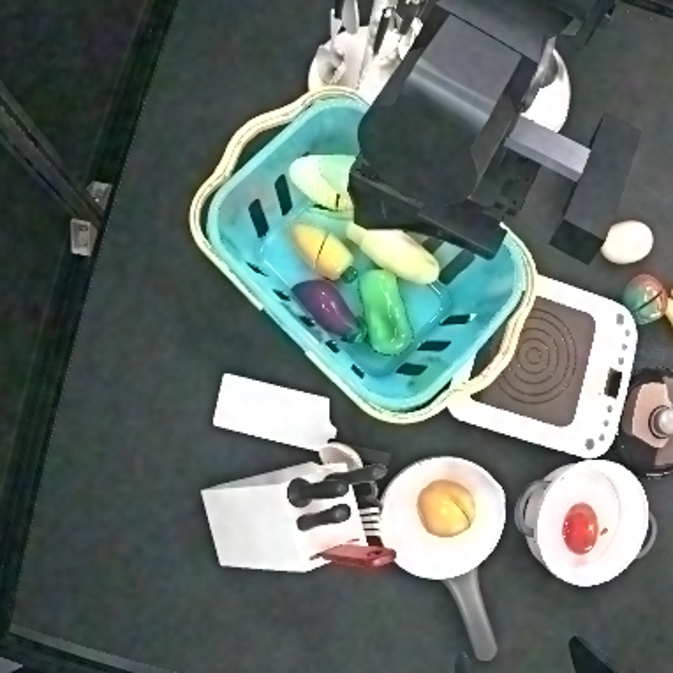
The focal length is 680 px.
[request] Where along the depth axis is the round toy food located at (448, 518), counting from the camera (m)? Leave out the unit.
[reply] 0.572
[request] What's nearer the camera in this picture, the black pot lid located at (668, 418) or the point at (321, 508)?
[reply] point at (321, 508)
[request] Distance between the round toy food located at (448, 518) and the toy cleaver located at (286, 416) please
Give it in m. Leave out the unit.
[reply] 0.174
